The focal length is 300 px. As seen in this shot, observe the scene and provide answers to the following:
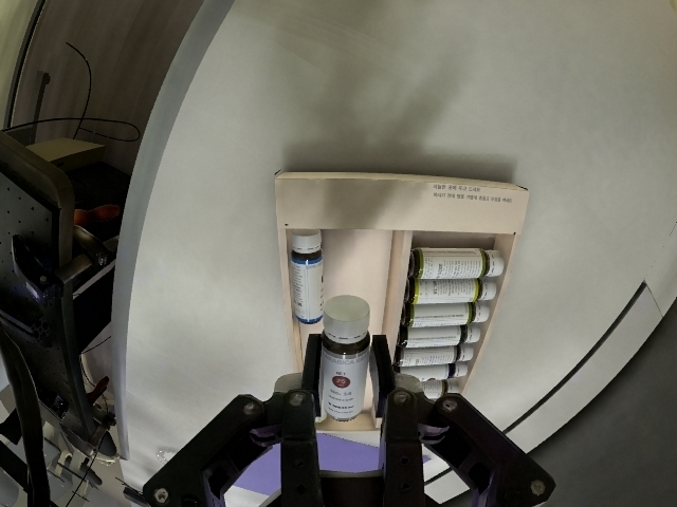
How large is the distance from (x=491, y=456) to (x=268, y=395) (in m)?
0.295

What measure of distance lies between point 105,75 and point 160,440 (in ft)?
3.915

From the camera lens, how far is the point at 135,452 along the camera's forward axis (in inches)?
17.43

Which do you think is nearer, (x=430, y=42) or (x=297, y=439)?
(x=297, y=439)

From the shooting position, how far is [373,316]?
0.263 meters

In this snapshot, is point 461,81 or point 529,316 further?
point 529,316

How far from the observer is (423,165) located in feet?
0.688

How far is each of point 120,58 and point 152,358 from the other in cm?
109.0

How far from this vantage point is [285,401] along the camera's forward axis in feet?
0.330

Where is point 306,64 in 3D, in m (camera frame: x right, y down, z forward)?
(-0.023, -0.132, 0.179)

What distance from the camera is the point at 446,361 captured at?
0.844 ft

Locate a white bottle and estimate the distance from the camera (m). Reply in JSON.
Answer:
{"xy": [474, 290], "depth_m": 0.225}

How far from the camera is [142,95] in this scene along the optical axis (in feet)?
2.561

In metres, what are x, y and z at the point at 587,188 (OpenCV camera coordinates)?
(0.238, -0.062, 0.211)

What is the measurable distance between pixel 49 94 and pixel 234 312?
1453 mm

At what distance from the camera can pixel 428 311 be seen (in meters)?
0.235

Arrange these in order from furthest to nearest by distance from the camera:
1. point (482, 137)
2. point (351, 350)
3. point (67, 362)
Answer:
point (67, 362)
point (482, 137)
point (351, 350)

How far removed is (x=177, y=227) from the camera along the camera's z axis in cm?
23.0
